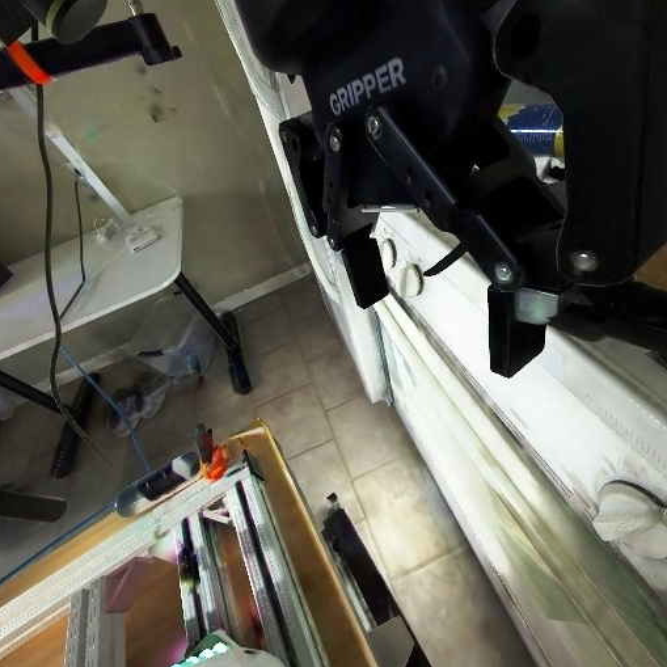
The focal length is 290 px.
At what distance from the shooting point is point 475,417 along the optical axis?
431 mm

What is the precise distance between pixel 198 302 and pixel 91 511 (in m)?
1.007

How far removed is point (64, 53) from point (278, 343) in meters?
1.401

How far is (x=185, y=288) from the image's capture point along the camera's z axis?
4.275ft

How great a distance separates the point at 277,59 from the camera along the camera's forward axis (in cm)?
8.7

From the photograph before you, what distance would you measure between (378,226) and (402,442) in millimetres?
870

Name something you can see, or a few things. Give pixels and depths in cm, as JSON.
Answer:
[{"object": "burner knob", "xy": [405, 283], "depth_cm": 45.0}]

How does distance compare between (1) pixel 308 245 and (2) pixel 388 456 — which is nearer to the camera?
(1) pixel 308 245

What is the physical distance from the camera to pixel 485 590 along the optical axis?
81.1cm

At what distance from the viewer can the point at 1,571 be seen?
1.172 metres

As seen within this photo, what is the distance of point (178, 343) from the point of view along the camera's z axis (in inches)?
56.28

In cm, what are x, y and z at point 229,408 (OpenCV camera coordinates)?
(-51.2, 36.8, 143.2)

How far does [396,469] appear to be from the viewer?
106.8 centimetres

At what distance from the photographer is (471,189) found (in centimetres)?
7.9

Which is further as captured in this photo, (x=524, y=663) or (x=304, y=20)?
(x=524, y=663)

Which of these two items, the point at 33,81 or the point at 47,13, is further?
the point at 33,81

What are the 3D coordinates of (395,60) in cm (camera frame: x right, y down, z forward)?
(1.6, -7.3, 7.9)

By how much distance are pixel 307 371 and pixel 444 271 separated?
115.0cm
